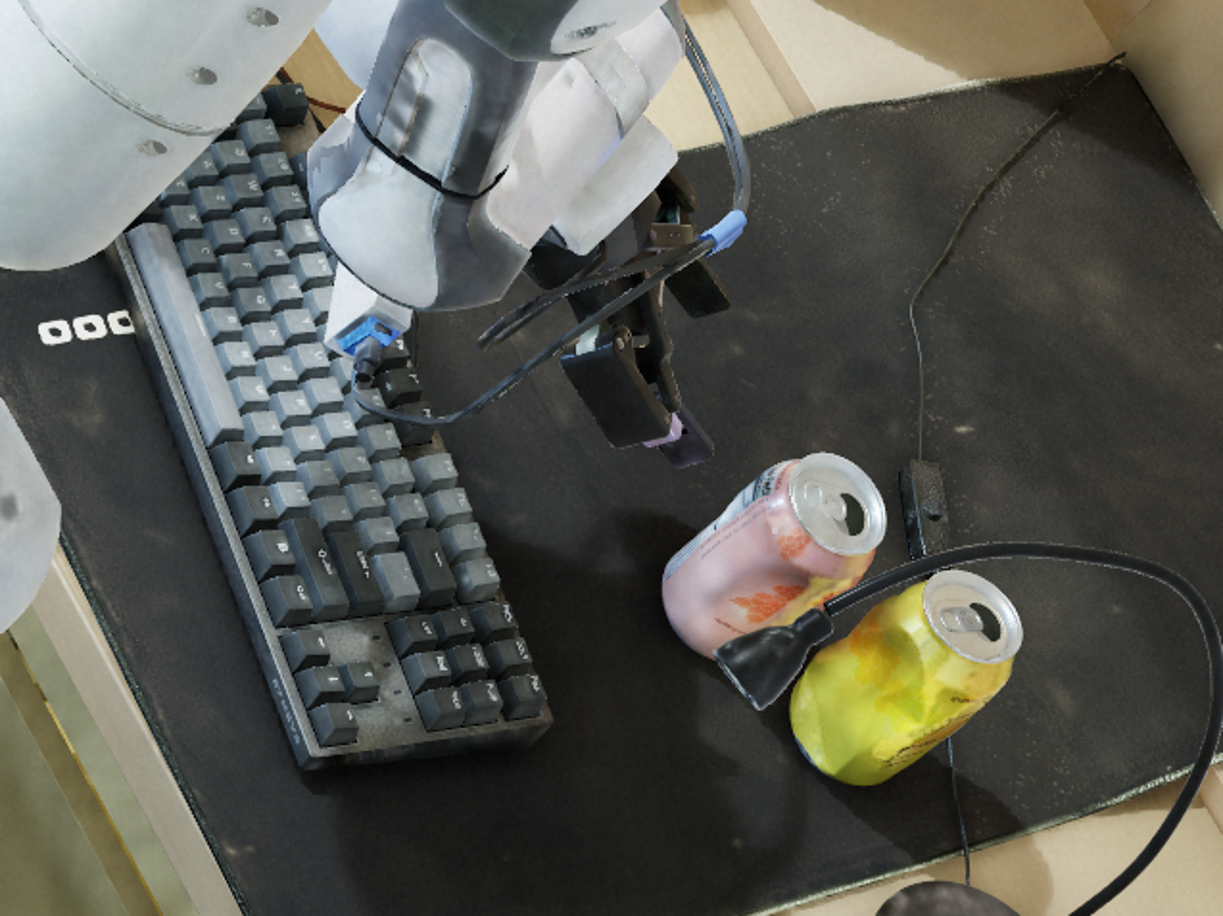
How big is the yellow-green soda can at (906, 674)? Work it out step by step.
Actual size ≈ 12.7 cm
Endpoints: (806, 756), (1005, 596)
Size in pixels = √((1005 − 806)² + (756 − 596)²) = 255 px
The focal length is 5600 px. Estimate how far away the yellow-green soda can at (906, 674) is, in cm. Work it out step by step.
Depth = focal length × actual size / size in pixels = 5600 × 12.7 / 255 = 278.9 cm
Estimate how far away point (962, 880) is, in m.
2.731
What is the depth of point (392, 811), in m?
2.554
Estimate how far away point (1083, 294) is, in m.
2.982
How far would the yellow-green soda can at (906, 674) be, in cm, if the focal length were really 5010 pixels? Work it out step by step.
Depth = focal length × actual size / size in pixels = 5010 × 12.7 / 255 = 249.5 cm
